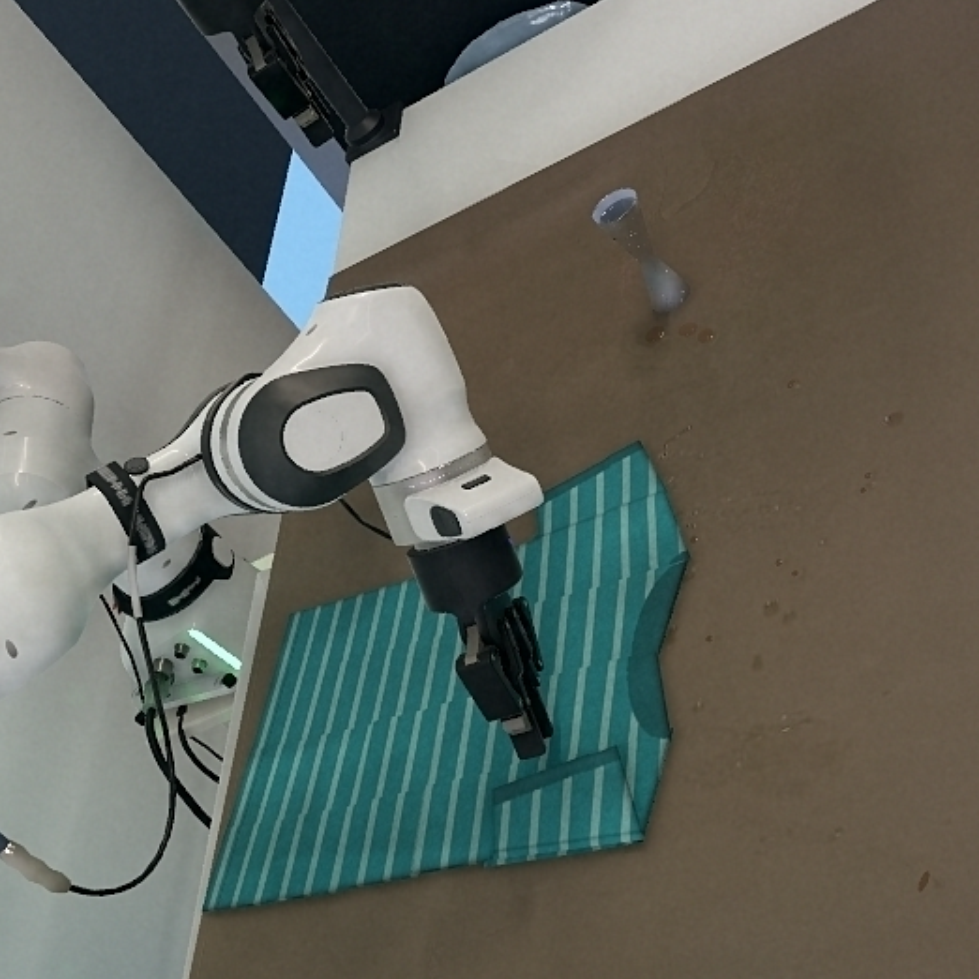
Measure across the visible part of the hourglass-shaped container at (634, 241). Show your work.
Physical span ≈ 12.4 cm
Endpoints: (607, 195), (673, 309)
Apparent span = sqrt((673 - 607)^2 + (309 - 195)^2) = 132 px
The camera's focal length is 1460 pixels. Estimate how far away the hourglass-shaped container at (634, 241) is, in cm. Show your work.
Distance = focal length * physical span / apparent span = 1460 * 12.4 / 132 = 137.2 cm
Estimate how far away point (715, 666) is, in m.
1.09
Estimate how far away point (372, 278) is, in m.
1.74
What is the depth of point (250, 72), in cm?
117.6
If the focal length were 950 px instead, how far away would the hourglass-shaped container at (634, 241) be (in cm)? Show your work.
Distance = focal length * physical span / apparent span = 950 * 12.4 / 132 = 89.2 cm
